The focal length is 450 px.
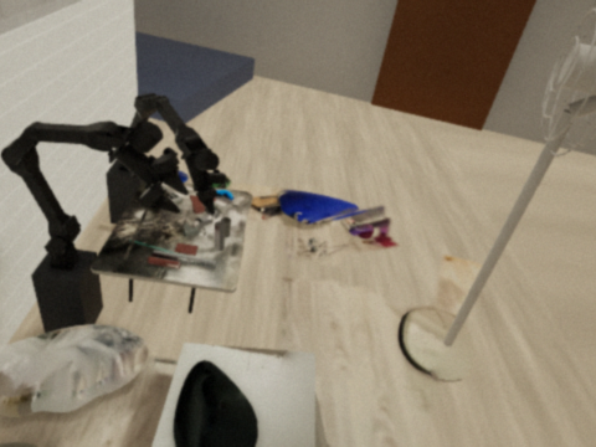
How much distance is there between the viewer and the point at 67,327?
4.515ft

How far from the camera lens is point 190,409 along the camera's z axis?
0.972 meters

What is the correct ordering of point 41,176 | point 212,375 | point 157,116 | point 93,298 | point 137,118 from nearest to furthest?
point 212,375 → point 41,176 → point 93,298 → point 137,118 → point 157,116

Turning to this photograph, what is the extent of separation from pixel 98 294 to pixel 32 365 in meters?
0.324

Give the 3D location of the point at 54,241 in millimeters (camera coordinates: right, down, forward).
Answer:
(-687, 50, 1217)

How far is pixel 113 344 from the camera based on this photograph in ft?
4.206

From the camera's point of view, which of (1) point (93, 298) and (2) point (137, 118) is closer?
(1) point (93, 298)

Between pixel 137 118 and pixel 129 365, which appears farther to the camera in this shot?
pixel 137 118

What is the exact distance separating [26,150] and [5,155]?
57 millimetres

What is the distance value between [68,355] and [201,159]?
693 mm

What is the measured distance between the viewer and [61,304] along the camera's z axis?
51.97 inches

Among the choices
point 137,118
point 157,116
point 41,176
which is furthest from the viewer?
point 157,116

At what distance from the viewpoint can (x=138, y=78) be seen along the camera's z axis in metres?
2.923

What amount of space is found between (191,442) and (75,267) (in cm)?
68.1

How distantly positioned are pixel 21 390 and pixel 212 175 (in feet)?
2.729

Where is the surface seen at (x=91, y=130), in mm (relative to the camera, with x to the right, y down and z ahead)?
(-495, -221, 1041)

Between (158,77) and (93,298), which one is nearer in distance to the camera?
(93,298)

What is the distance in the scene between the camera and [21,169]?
1097 millimetres

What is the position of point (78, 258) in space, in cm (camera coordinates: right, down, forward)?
(-67.7, 10.9, 134.0)

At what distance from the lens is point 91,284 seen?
137.3cm

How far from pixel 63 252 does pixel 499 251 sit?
1.267 metres

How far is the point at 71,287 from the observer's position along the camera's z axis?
127.9 cm

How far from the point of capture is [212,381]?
103.7cm
